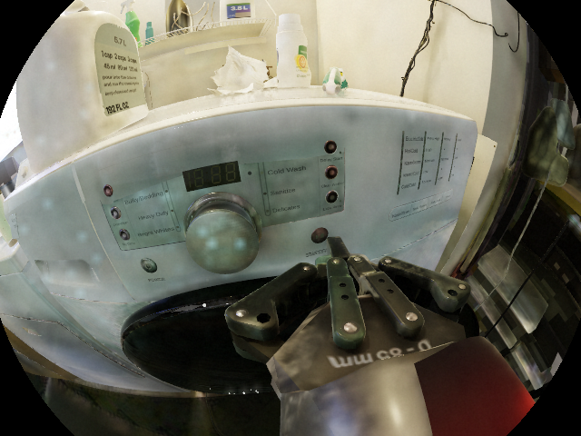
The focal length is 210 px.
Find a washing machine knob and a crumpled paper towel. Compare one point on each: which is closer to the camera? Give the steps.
Washing machine knob: at (234, 247), depth ~ 13.4 cm
Crumpled paper towel: at (241, 68), depth ~ 49.3 cm
Comparison: 13.4 < 49.3
Closer: washing machine knob
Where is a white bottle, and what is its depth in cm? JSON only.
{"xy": [290, 54], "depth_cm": 43.8}
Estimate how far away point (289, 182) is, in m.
0.152
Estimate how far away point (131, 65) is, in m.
0.208
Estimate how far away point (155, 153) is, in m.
0.120
